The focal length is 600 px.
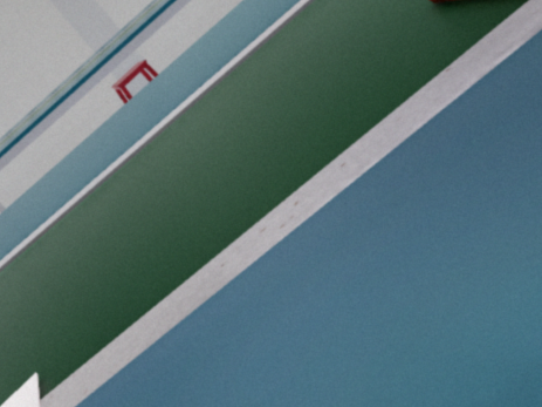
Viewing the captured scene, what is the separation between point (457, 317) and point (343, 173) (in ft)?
0.55

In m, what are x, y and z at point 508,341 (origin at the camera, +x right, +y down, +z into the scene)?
(0.080, 0.048, 0.214)

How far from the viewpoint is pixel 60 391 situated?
39.6cm

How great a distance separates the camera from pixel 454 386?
8.35 inches

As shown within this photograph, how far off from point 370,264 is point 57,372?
27.2cm

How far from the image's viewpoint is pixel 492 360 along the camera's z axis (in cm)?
21.2

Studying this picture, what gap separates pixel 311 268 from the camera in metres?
0.33

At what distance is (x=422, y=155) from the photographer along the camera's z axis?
348 mm

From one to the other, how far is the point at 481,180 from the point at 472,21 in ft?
0.68

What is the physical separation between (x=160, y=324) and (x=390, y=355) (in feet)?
0.61

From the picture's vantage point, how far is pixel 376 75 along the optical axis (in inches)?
19.65

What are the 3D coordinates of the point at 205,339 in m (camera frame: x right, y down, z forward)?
(-0.038, 0.078, 0.334)

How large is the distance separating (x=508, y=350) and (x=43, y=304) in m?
0.49

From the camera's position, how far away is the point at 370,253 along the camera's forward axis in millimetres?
304

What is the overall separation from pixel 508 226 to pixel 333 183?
5.58 inches

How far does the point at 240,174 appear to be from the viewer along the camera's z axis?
1.707ft

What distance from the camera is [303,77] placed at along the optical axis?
618 mm

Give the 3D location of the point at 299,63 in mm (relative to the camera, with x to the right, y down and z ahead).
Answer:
(26, -147, 667)
